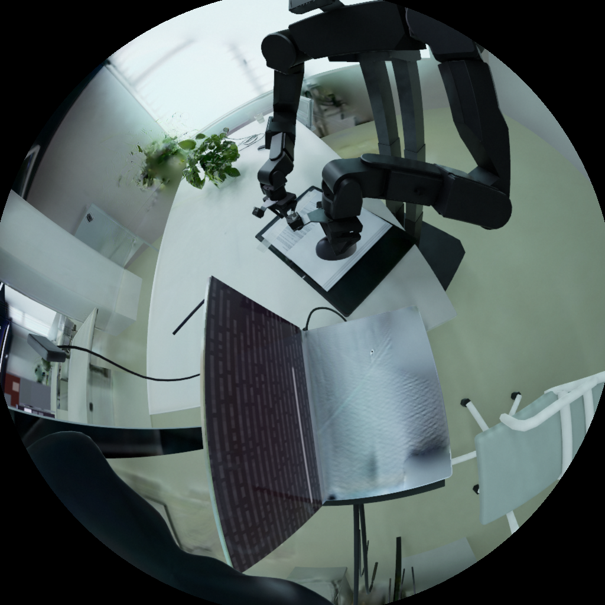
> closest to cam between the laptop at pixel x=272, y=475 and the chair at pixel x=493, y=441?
Should be the laptop.
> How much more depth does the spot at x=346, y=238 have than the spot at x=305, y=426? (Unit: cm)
My estimate is 8.6 cm.
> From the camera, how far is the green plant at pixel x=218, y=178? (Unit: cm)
The green plant at pixel x=218, y=178 sits about 103.4 cm away.
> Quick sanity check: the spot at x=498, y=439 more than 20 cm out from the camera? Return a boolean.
True
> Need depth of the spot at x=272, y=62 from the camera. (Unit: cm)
Maybe 30.6 cm.
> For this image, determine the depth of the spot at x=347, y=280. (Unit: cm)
Its depth is about 59.8 cm.
